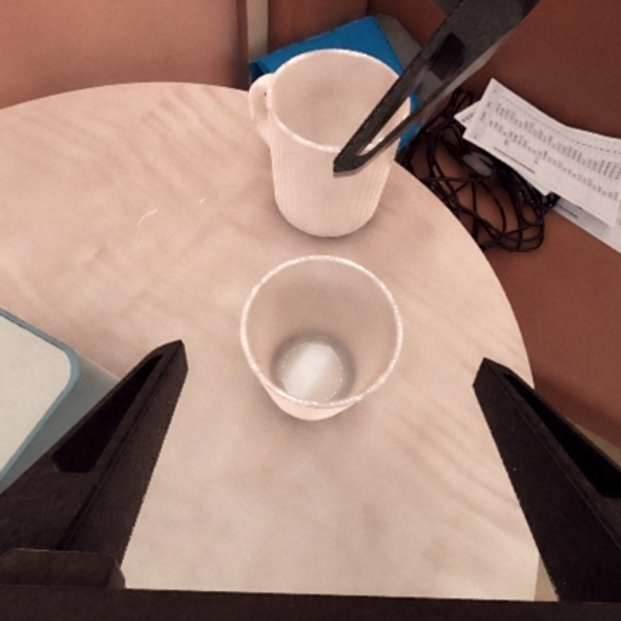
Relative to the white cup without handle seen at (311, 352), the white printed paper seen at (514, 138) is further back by 0.424 m.
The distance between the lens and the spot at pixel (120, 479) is 0.076 m.
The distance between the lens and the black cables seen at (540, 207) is 0.673 m.
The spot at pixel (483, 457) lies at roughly 0.240 m from the camera.
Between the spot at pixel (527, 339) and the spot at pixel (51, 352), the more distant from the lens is the spot at pixel (527, 339).
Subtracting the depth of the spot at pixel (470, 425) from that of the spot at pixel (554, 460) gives -0.165 m.
